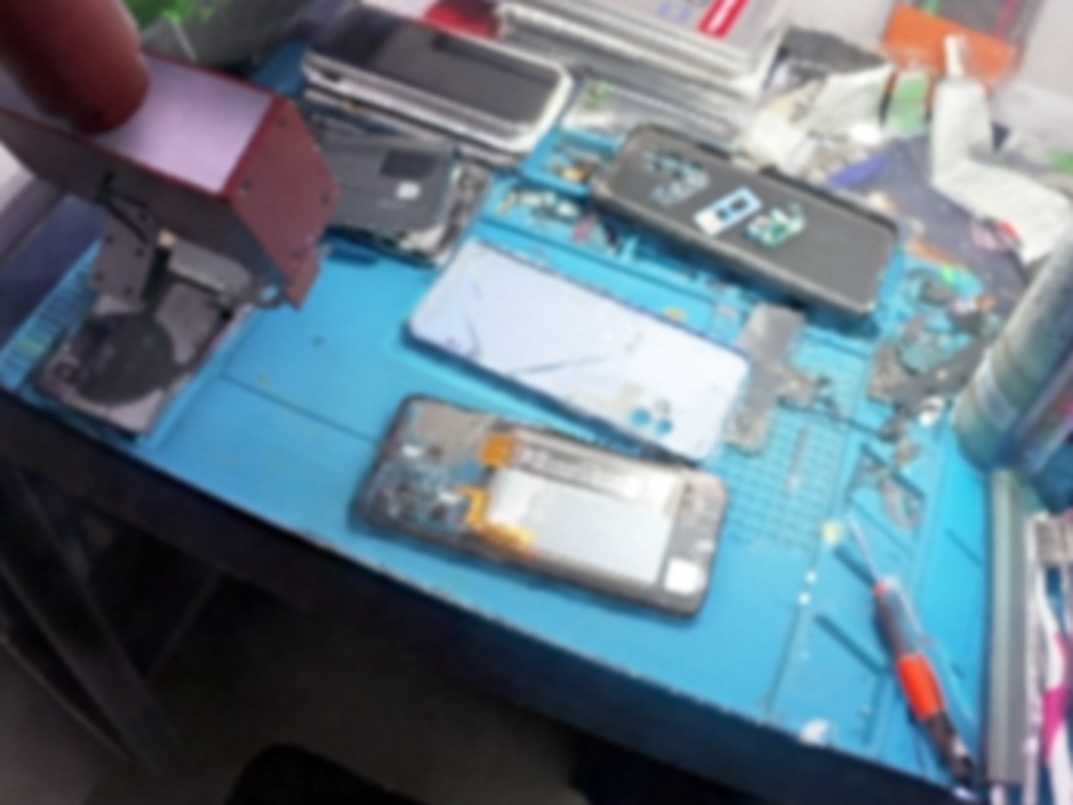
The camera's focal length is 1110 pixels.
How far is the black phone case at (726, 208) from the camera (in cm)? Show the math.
True size ≈ 17.1 cm
Edges: (608, 159), (885, 275)
Apparent size = √((885 − 608)² + (275 − 159)²) = 300 px
Depth = focal length × true size ÷ apparent size = 1110 × 17.1 ÷ 300 = 63.3 cm
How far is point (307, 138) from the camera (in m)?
0.387
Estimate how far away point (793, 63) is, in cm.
71.9
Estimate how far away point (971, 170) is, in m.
0.671
